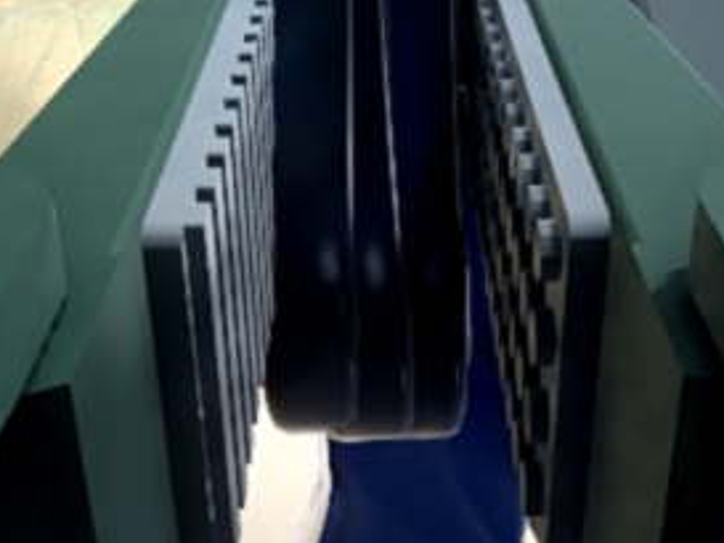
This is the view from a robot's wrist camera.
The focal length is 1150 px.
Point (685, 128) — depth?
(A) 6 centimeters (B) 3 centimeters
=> A
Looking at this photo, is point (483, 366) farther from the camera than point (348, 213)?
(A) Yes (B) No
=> A
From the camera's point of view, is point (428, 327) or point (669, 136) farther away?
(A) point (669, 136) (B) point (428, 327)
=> B
